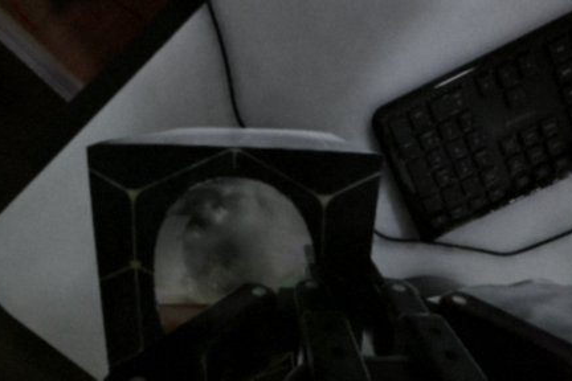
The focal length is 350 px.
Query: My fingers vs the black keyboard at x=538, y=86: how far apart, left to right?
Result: Right 205 mm.
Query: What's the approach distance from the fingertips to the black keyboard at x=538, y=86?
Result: Around 164 mm.
